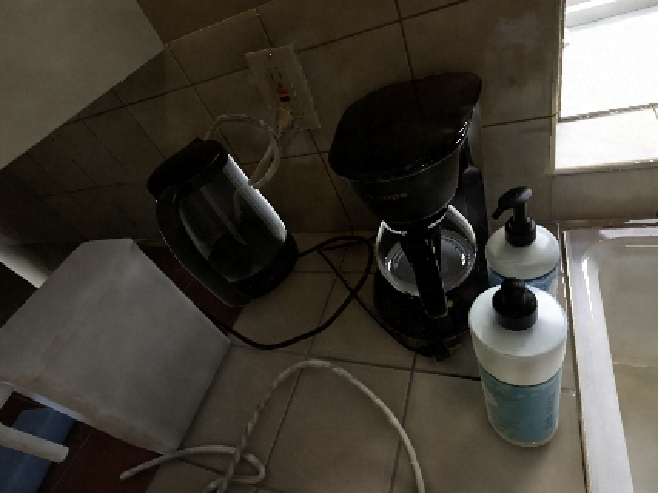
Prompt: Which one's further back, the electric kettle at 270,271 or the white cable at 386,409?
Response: The electric kettle

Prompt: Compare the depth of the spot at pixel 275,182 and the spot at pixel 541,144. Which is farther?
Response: The spot at pixel 275,182

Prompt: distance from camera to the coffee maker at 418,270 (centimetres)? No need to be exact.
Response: 36 cm

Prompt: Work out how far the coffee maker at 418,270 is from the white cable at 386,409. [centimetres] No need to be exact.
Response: 14 cm

